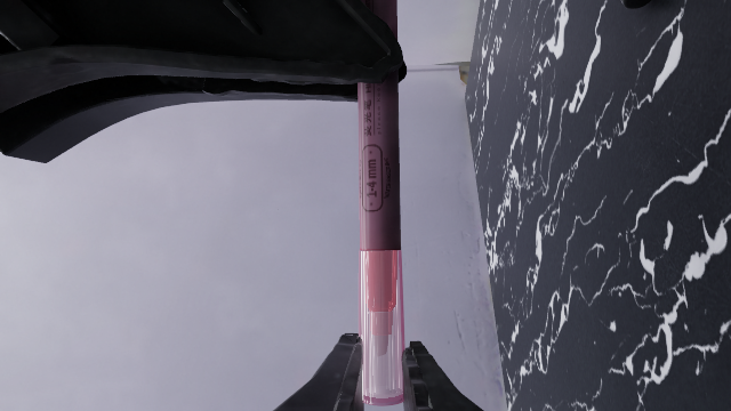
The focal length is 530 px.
**Question:** The distance from the gripper fingertips to the pink pen located at (372,96) is what in metres? Digits only.
**Answer:** 0.061

